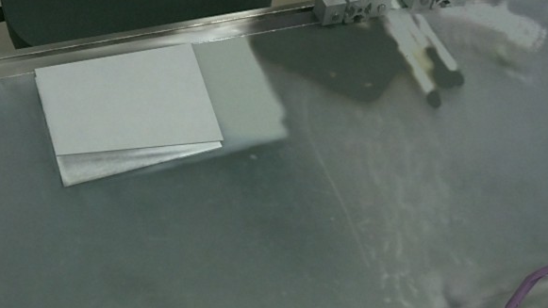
- How far off is the white paper at pixel (83,106) from the spot at (494,146)?
A. 28.3 in B. 15.7 in
- B
- farther from camera: the white paper at pixel (83,106) or the spot at (145,26)?
A. the white paper at pixel (83,106) B. the spot at (145,26)
- B
- At what distance from the camera does the spot at (254,8) appear?
A. 48.1 in B. 90.5 in C. 170.2 in D. 25.6 in
- A
- As seen in the photo, which lies farther from the camera: the spot at (236,45) or the spot at (229,277)?
A. the spot at (229,277) B. the spot at (236,45)
- B
- Depth check: is the spot at (494,146) in front of the spot at (340,266) from the camera's point of view?
A. No B. Yes
- A
- What's the depth to the spot at (359,290)?
A. 22.7 in B. 8.1 in C. 13.6 in
- A
- How much distance lies between the spot at (254,8) and the spot at (359,290), point to point?
A. 29.4 in B. 63.8 in
- A
